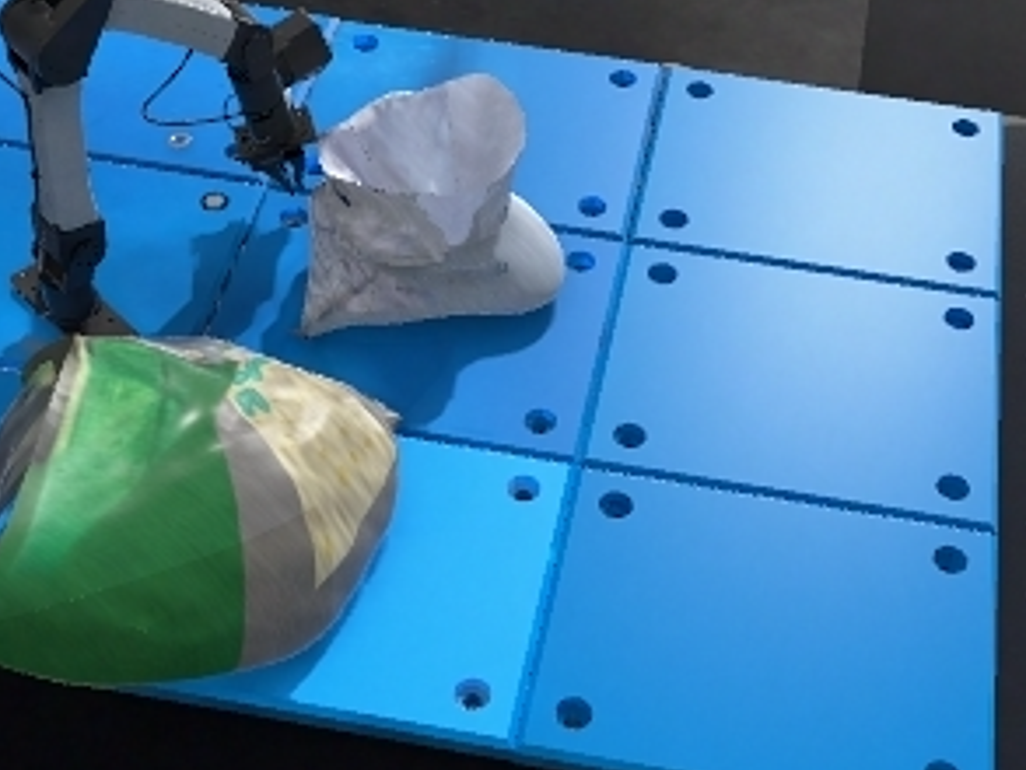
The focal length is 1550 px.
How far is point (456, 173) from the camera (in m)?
1.944
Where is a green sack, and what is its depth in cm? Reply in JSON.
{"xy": [215, 449], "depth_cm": 159.3}
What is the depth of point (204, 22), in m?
1.777
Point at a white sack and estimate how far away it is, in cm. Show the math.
Location: (442, 236)
Endpoints: (401, 91), (428, 318)
Apparent size = sqrt((428 - 401)^2 + (318 - 91)^2) = 229 px
Real size ≈ 28.5 cm
Distance = focal length * real size / apparent size = 1550 * 28.5 / 229 = 192.9 cm
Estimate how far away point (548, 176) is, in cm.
215.6
